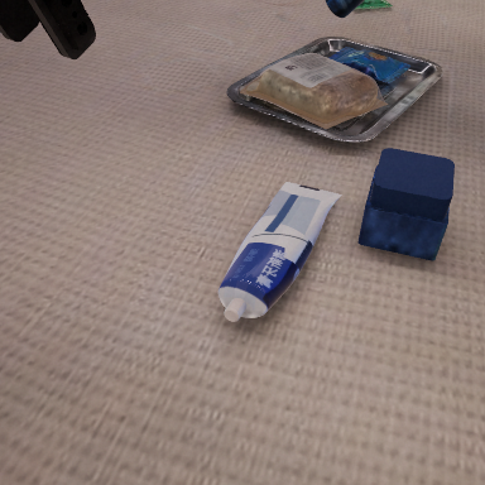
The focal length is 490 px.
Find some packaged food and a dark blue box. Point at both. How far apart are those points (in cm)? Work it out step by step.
Packaged food: pixel (310, 81), depth ≈ 52.2 cm
Dark blue box: pixel (399, 201), depth ≈ 36.2 cm
Offset across the image ≈ 15.3 cm
Depth offset = 52.2 − 36.2 = 16.0 cm
Total distance = √(offset across the image² + depth offset²) = √(15.3² + 16.0²) = 22.1 cm
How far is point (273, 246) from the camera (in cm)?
34.8
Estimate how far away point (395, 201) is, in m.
0.363
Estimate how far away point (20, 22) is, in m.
0.268
